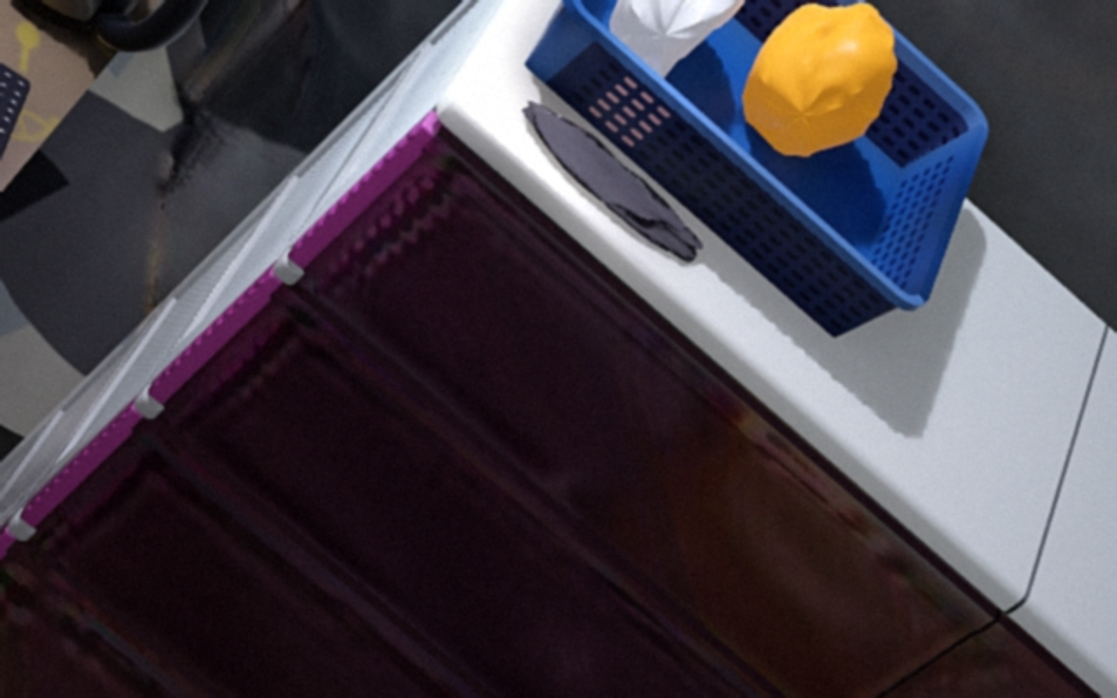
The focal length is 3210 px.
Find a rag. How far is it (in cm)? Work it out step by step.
Location: (672, 231)
Edges: (526, 106), (696, 256)
Size in the image = sqrt((696 - 526)^2 + (256 - 106)^2) = 227 px
Real size: about 17.5 cm
Depth = focal length * real size / size in the image = 3210 * 17.5 / 227 = 247.5 cm
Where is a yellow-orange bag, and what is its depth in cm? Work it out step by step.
Location: (843, 67)
Edges: (762, 137), (881, 19)
Size in the image = sqrt((881 - 762)^2 + (137 - 19)^2) = 168 px
Real size: about 13.7 cm
Depth = focal length * real size / size in the image = 3210 * 13.7 / 168 = 261.8 cm
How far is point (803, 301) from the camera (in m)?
2.517
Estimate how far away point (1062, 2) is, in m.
2.714
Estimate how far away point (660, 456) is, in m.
2.535
